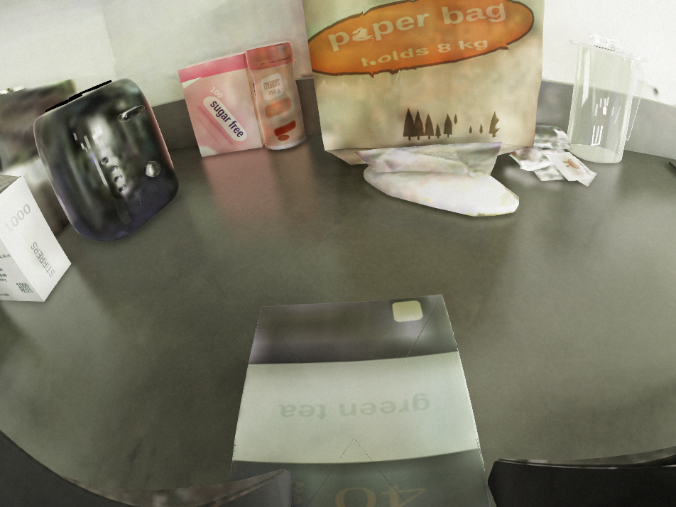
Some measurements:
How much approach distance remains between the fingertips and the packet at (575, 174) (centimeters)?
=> 32.6
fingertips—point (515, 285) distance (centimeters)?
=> 21.8
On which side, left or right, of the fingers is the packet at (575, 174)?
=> right
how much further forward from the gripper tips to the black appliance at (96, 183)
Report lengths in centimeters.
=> 26.8
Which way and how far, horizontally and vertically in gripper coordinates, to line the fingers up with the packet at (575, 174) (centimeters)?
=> 28.6 to the right and 10.4 up
